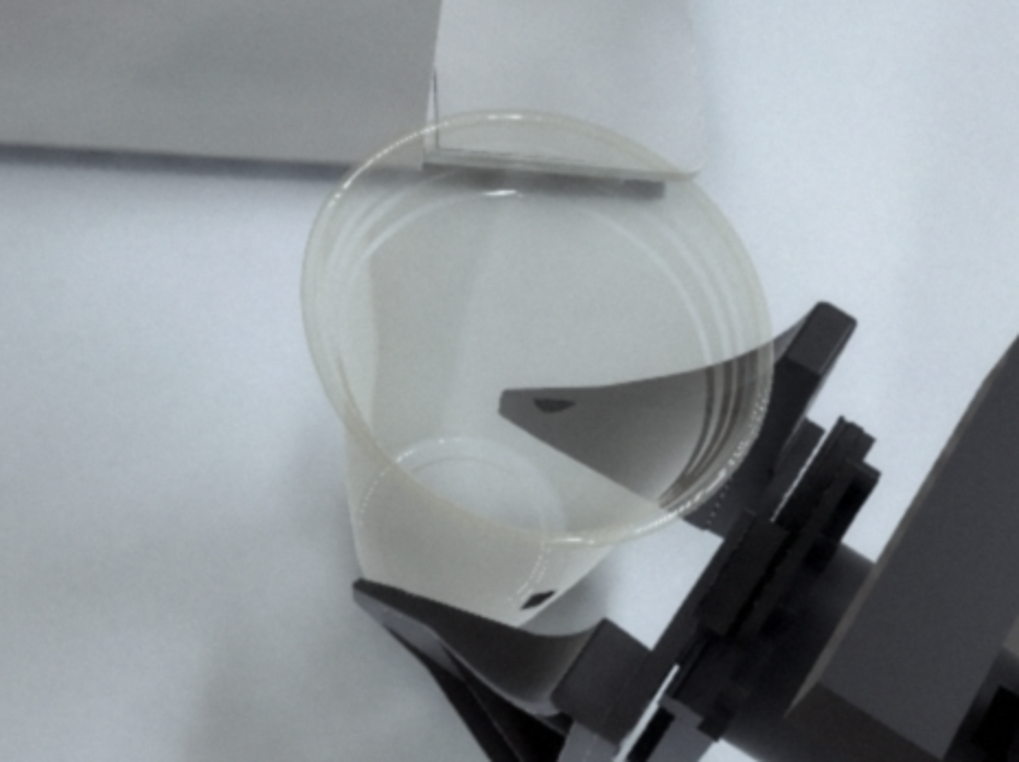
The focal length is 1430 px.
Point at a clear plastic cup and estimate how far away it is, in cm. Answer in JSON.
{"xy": [584, 204], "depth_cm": 32.0}
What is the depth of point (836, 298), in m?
0.52
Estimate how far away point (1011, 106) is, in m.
0.57
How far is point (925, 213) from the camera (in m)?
0.54
